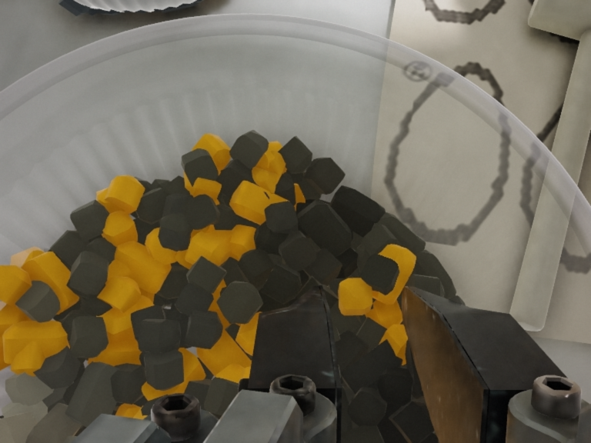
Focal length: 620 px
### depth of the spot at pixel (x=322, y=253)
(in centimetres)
Around 15.5 cm.

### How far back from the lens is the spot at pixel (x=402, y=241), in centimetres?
The depth is 15.6 cm.

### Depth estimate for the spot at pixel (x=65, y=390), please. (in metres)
It's roughly 0.146 m from the lens.

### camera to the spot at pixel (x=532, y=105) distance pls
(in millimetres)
It's roughly 193 mm from the lens.

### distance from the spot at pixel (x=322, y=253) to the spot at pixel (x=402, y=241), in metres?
roughly 0.020 m

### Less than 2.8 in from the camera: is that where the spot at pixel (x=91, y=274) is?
No

